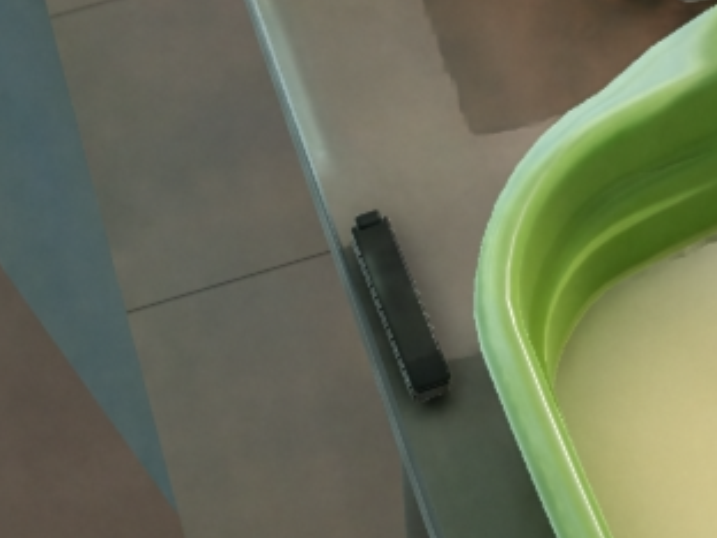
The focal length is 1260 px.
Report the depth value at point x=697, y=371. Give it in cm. Approximately 49.4 centimeters.
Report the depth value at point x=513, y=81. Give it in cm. Approximately 61.9 centimeters.
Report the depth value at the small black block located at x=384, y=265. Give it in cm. Approximately 56.0 centimeters.
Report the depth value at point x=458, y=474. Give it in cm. Approximately 53.5 centimeters.
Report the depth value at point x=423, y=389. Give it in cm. Approximately 53.6 centimeters.
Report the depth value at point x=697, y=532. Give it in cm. Approximately 46.9 centimeters.
